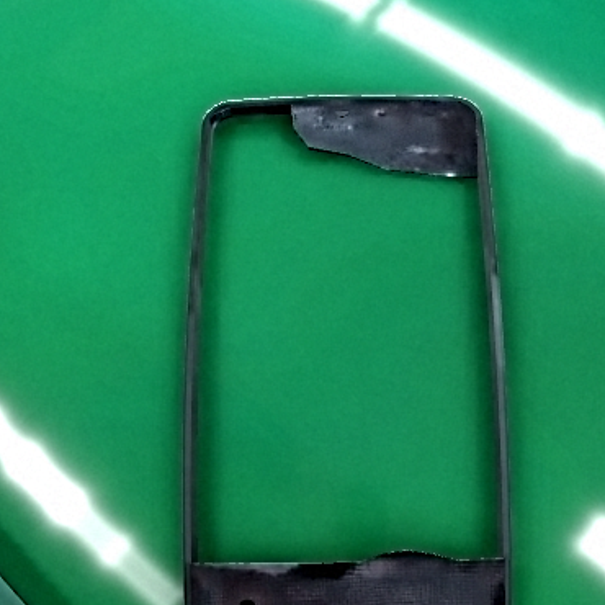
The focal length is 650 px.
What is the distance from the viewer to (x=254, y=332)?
6.46 inches

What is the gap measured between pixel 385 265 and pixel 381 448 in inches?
1.86

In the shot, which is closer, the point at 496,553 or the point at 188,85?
the point at 496,553

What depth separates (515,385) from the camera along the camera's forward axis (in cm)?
15.4

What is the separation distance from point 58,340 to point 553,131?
0.152 m

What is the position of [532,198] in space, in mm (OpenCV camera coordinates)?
(62, -30, 170)

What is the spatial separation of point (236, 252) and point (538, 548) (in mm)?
108

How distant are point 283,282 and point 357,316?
21 millimetres

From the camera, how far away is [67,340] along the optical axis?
0.552ft

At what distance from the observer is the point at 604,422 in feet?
0.490

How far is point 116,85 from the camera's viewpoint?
194 mm

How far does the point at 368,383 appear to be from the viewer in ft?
0.517

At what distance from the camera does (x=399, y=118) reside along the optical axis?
174 mm

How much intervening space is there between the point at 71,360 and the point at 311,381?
0.065 meters

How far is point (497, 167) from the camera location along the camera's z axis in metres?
0.174

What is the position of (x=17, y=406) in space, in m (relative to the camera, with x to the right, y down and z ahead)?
(-0.079, 0.026, 0.164)

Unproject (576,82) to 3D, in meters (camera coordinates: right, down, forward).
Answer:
(0.082, -0.071, 0.182)

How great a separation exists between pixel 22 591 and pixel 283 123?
147 mm

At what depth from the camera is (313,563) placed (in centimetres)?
13.8
